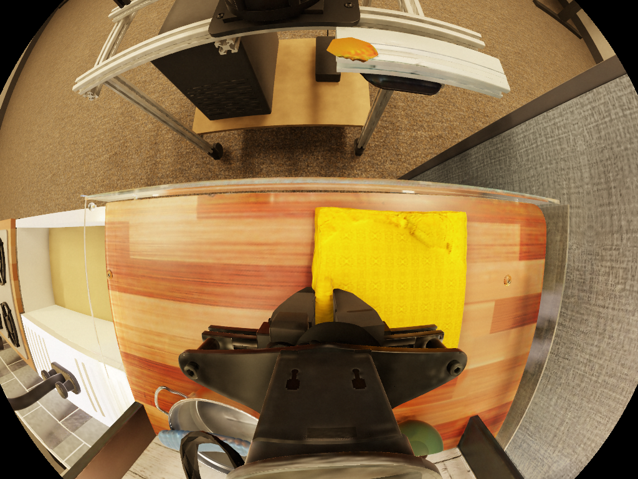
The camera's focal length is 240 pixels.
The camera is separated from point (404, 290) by 0.14 meters.
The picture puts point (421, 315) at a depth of 0.14 meters.
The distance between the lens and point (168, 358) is 0.15 meters.
